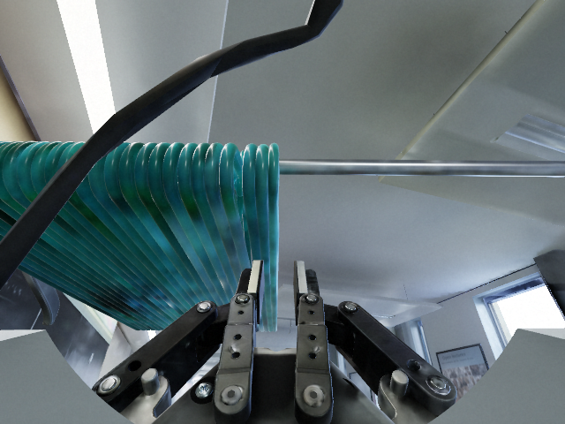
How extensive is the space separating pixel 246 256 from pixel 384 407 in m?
0.16

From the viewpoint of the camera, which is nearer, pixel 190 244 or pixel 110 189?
pixel 110 189

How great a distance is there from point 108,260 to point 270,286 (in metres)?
0.16

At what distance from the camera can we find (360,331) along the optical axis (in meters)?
0.13

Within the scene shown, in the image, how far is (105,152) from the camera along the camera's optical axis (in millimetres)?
62

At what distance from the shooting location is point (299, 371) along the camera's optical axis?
0.10 metres

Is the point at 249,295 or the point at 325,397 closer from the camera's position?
the point at 325,397

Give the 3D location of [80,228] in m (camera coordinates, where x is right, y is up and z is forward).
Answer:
(-0.148, -0.012, 0.210)

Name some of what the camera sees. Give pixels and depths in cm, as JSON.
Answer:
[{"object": "green hanger", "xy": [271, 181], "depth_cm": 17.4}]

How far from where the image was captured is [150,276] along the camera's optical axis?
28.6cm

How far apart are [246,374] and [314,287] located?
0.245 ft

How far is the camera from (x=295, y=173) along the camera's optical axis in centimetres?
45.4

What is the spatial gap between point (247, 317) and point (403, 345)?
0.07 metres

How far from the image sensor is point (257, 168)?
0.17 m

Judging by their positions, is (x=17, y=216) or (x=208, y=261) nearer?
(x=17, y=216)

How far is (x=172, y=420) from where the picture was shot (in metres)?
0.09

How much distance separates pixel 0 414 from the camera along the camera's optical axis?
0.01 m

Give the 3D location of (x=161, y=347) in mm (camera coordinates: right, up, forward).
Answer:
(-49, -55, 116)
